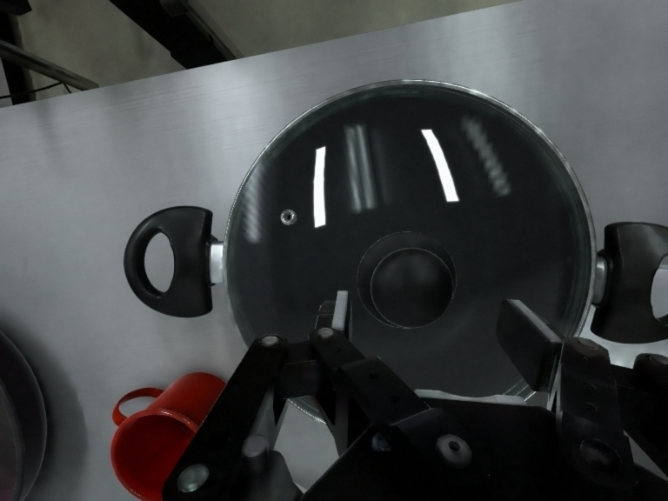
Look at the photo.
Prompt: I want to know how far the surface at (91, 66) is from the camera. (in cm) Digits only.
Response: 123.3

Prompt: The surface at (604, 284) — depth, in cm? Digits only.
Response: 22.2

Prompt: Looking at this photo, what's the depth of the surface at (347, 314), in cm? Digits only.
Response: 13.1

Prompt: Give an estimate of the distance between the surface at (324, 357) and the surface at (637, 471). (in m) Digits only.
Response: 0.075

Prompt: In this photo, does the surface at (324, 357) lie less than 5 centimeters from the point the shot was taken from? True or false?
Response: false

